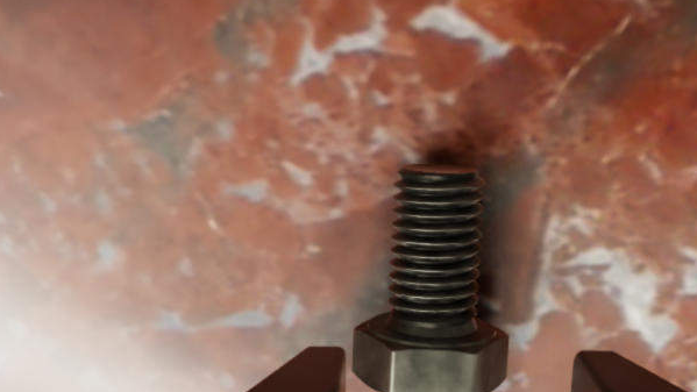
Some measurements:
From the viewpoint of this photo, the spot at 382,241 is 16.6 cm away.
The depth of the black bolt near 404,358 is 14.8 cm.
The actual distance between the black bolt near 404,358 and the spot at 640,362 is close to 4.6 cm.
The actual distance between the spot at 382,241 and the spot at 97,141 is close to 4.7 cm.
